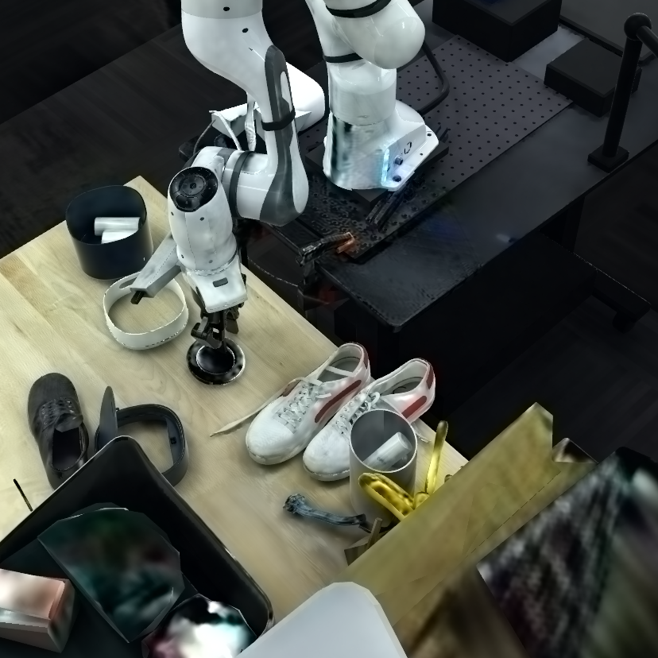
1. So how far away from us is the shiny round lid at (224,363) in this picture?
1.77 metres
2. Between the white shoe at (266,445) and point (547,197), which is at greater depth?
point (547,197)
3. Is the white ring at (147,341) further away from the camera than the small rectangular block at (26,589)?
yep
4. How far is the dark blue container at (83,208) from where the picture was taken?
1.91 metres
